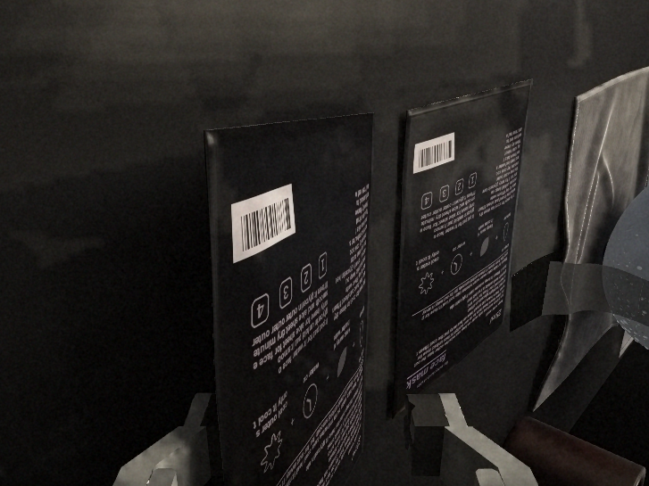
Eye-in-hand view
### Measured from the camera, is pixel 495,153 farther than pixel 273,328?
yes

### What distance is the face mask packet near 448,193 from the camera at? Report lengths in centimeters.
about 29.2 cm

### What is the distance between the camera and pixel 262,269? Report lengths in centimeters.
about 14.2 cm

### Tell me which of pixel 70,124 and pixel 305,294 is more distant from the lens.
pixel 305,294

### does pixel 257,408 exceed 40 cm in distance from the camera
no

